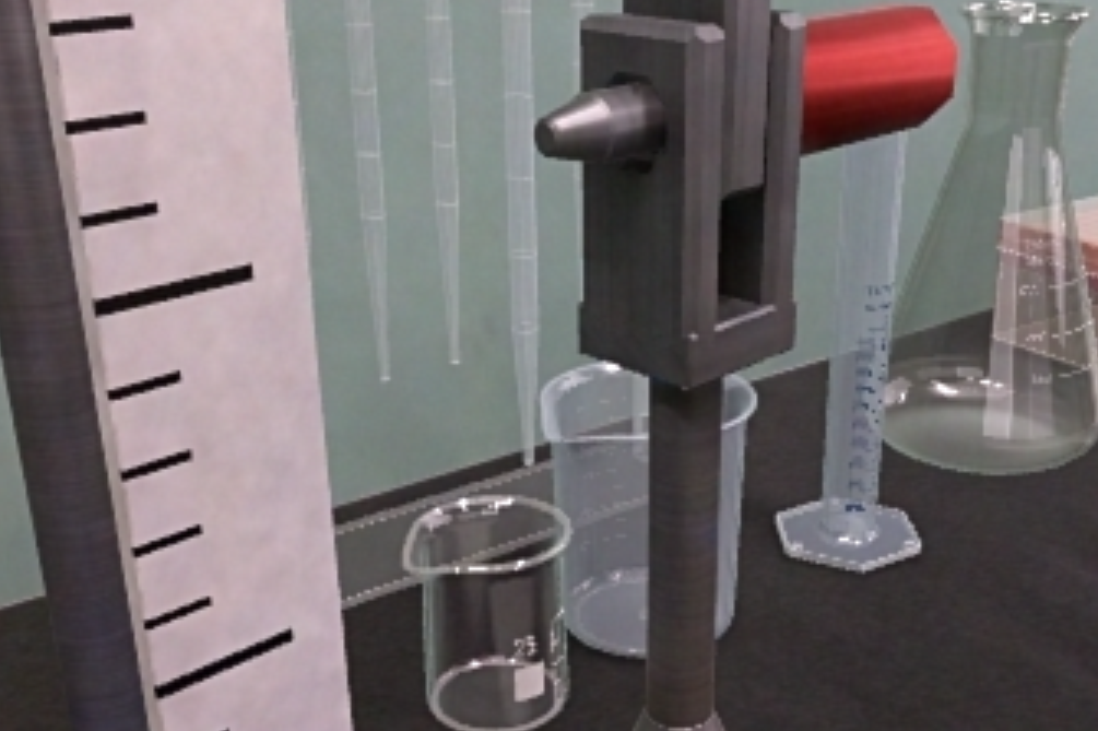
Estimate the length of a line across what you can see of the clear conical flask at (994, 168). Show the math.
True size ≈ 14.9 cm
Opposite edges: (994, 0), (994, 475)
Size in pixels = 475 - 0 = 475 px
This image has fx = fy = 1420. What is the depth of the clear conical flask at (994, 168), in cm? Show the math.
Distance from the camera = focal length * true size / size in pixels = 1420 * 14.9 / 475 = 44.5 cm
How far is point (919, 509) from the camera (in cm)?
45.5
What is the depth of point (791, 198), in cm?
10.8
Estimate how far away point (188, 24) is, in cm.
15.5
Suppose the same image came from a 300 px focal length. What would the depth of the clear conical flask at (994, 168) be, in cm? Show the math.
Distance from the camera = focal length * true size / size in pixels = 300 * 14.9 / 475 = 9.4 cm
